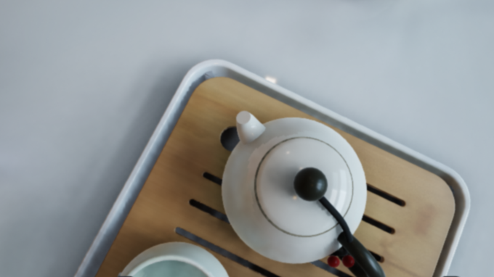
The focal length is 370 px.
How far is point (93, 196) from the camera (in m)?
0.253
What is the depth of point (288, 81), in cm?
27.5
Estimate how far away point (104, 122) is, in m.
0.262
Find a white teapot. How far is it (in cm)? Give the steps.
Pixel: (290, 252)
Endpoints: (292, 263), (331, 129)
Size in pixels = sqrt((331 - 292)^2 + (263 - 129)^2) = 140 px
Actual size: about 7.4 cm
Depth = focal length * actual size / size in pixels = 370 * 7.4 / 140 = 19.6 cm
